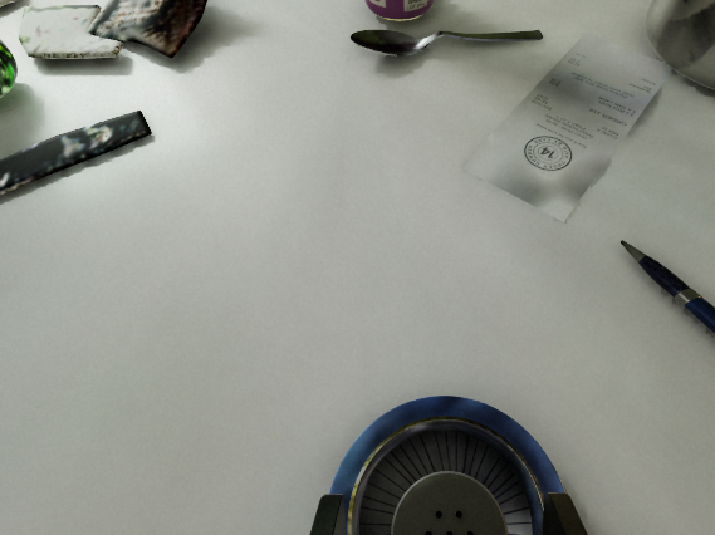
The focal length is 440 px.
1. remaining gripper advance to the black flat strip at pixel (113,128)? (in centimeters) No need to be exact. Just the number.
22
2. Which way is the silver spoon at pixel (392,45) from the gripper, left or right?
left
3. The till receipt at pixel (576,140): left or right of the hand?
right
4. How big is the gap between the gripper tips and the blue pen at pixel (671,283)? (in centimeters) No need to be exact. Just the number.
19
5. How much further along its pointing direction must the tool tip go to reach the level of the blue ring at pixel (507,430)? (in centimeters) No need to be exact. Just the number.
5
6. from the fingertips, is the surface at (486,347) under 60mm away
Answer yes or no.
no
